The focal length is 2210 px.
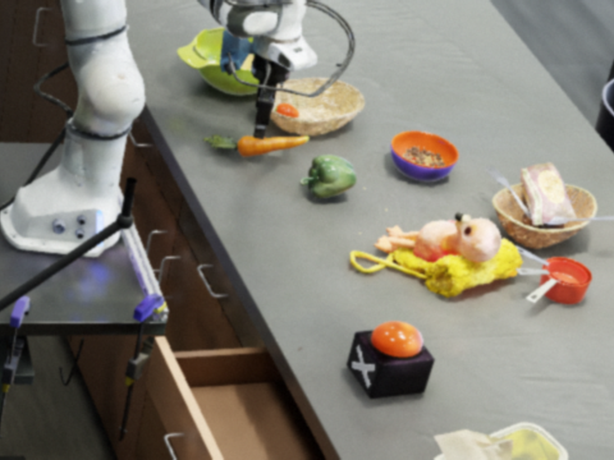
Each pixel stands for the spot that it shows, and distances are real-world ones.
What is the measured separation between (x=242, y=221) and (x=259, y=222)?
0.104 feet

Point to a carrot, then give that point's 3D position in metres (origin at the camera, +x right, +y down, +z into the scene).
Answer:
(266, 147), at (-0.078, -0.160, 4.305)

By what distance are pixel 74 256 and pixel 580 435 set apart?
93.3cm

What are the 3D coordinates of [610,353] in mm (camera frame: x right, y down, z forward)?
(548, 223, 3998)

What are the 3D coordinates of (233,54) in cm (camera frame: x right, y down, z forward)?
(-13.8, -33.0, 415.4)

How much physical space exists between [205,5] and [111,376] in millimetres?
1030

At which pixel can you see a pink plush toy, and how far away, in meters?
(476,233), 4.008 meters

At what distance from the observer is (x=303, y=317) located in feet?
12.830

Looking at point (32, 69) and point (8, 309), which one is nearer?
point (8, 309)

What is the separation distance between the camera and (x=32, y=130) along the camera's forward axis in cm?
534.3

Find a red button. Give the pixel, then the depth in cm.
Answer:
(394, 348), 371.5 cm

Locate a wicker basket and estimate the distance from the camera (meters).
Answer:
(518, 231), 4.211 meters

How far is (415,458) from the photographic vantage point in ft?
11.912

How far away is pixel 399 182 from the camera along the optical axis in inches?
171.93

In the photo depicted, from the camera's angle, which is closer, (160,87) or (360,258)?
(360,258)

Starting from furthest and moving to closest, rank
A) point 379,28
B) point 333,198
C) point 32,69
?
point 32,69
point 379,28
point 333,198

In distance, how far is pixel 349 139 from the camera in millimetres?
4470

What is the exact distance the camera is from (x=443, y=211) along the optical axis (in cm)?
430.4

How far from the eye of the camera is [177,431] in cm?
376.1

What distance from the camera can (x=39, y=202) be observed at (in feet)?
13.257

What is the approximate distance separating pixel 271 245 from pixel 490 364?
47.9cm
